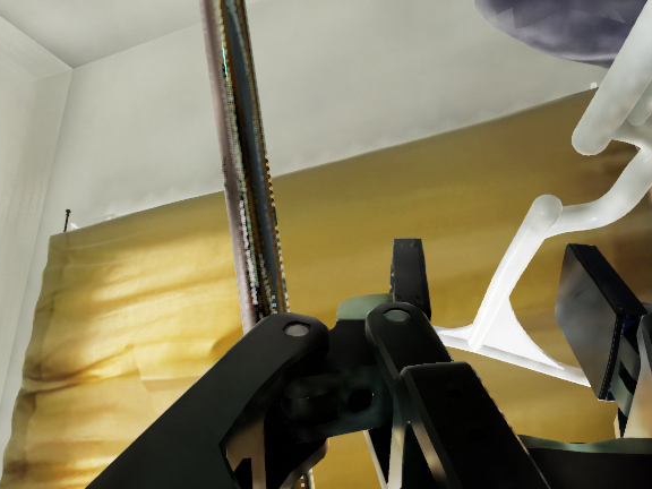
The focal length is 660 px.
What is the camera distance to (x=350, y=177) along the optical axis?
5.043 feet

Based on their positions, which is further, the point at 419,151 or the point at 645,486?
the point at 419,151

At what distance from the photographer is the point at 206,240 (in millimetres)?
1749

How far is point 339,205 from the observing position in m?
1.532

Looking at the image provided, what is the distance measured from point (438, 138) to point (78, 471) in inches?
45.79

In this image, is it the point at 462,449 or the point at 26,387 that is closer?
the point at 462,449

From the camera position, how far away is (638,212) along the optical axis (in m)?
1.194

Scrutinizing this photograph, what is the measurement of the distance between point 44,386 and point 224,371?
1.854m

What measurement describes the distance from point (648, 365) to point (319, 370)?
0.186ft

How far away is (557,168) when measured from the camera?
4.428ft

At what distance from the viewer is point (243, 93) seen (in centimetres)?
27.8

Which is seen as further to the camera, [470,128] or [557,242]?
[470,128]

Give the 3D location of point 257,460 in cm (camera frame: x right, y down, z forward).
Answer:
(-1.1, 3.4, 10.4)

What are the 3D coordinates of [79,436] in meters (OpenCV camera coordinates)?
(-0.609, 0.475, 1.674)

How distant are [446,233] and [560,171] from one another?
0.271m

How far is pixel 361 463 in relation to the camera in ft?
4.252

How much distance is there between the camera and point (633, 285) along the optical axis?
1185mm
